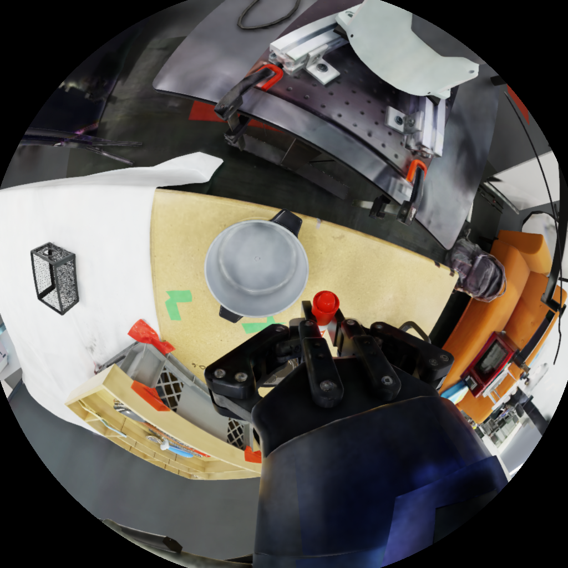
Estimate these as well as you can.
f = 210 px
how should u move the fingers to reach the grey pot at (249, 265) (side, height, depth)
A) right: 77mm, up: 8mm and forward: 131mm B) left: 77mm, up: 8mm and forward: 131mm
B)
